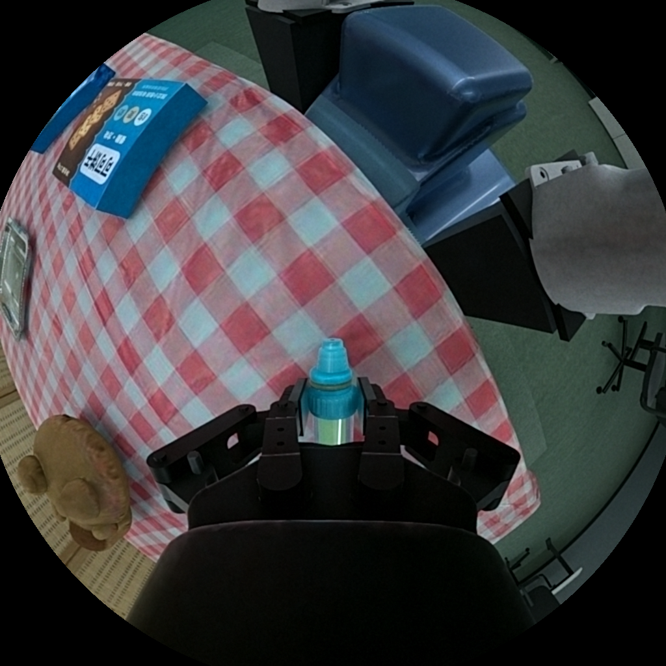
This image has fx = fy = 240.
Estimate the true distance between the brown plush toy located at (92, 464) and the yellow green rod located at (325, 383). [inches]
around 10.5 inches
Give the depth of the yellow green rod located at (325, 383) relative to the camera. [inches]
around 5.2 inches
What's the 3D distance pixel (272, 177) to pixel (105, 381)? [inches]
around 10.9 inches
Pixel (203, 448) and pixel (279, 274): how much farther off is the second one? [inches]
around 4.0 inches
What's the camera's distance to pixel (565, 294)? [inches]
around 6.1 inches
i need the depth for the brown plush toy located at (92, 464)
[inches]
around 5.3 inches
